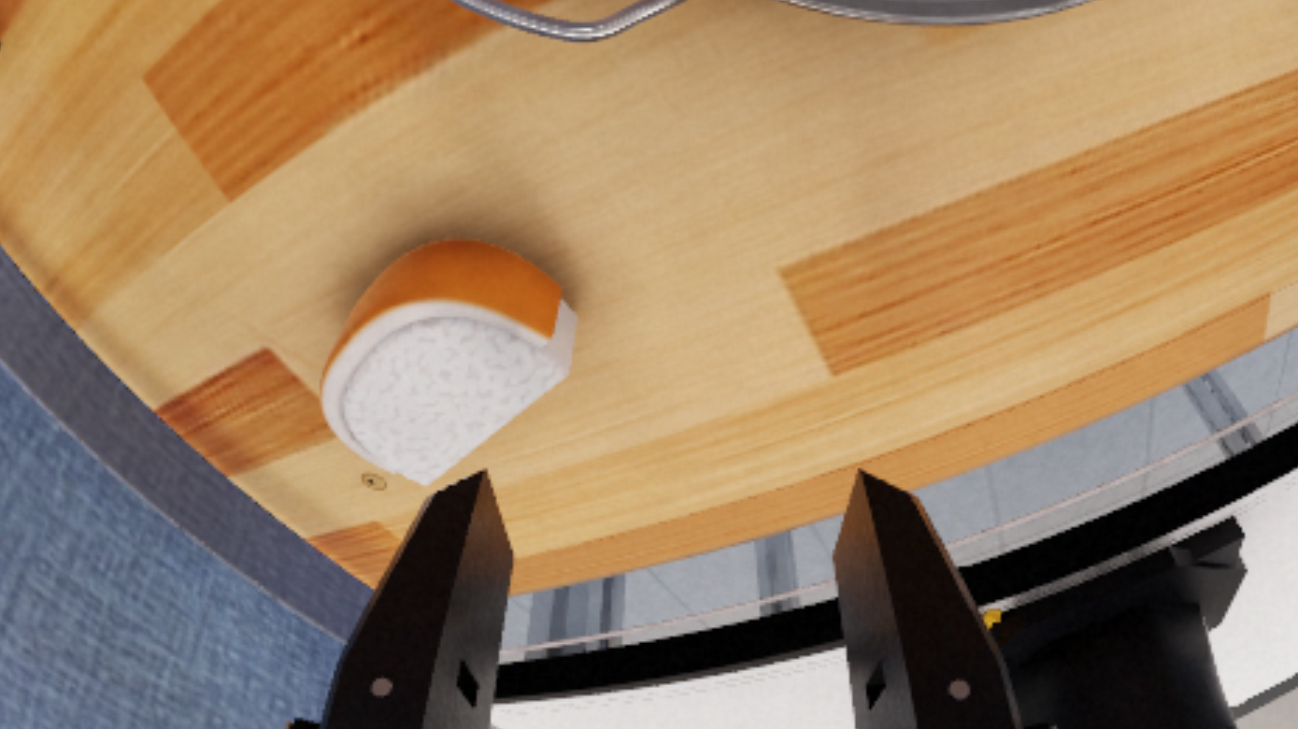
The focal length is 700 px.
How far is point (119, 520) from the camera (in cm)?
14.0
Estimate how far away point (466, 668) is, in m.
0.084
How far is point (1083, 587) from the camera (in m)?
0.220
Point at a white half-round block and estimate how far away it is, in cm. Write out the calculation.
Pixel: (435, 393)
Endpoints: (379, 274), (501, 428)
Apparent size = √((501 − 379)² + (428 − 274)²) = 196 px
Actual size ≈ 3.8 cm
Depth = focal length × actual size ÷ apparent size = 700 × 3.8 ÷ 196 = 13.6 cm
